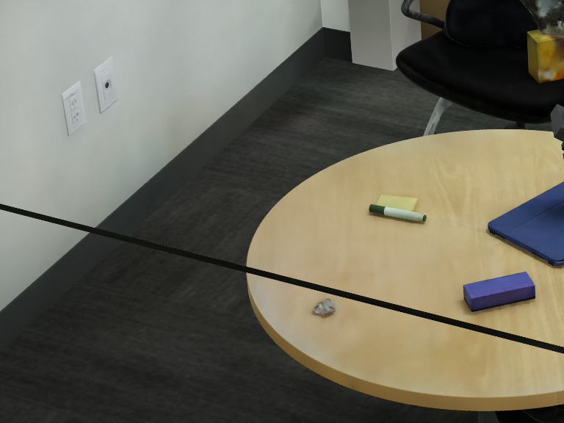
The marker @ (x=379, y=208) and the yellow carton @ (x=544, y=48): distance (cm)? Round it. Just the number.
104
Which object lies further away from the lens, the point at (x=337, y=339) or the yellow carton @ (x=544, y=48)?
yellow carton @ (x=544, y=48)
distance from the purple block @ (x=523, y=289) to the point at (x=225, y=408) (cm)? Round it. Just the number.
119
What's the length of the vector from the tablet @ (x=553, y=221) to the point at (x=214, y=227) (cm)? Round it. Just the number.
162
What's the camera depth reading for the marker @ (x=379, y=208) (cm)? Round it. Just the number.
390
Of the point at (x=324, y=421) and the tablet @ (x=553, y=221), which has the smaller depth?
tablet @ (x=553, y=221)
